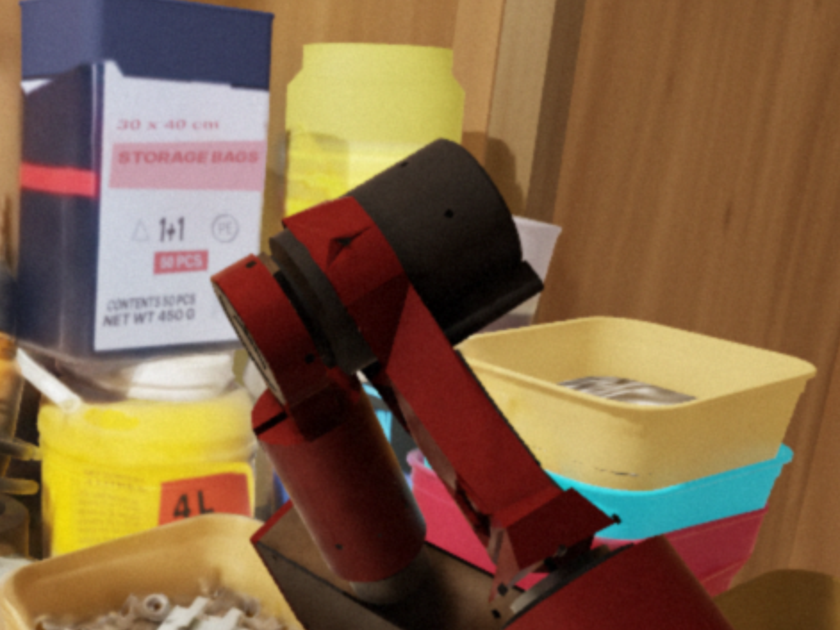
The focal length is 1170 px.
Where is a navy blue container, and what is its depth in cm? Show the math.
Location: (116, 206)
Edges: (19, 174), (263, 178)
Size in pixels = sqrt((263 - 19)^2 + (178 - 174)^2) = 244 px
Real size ≈ 17.3 cm
Distance = focal length * real size / size in pixels = 1170 * 17.3 / 244 = 83.0 cm
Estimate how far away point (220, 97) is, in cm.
81.6
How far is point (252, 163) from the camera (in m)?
0.843
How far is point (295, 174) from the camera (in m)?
1.006
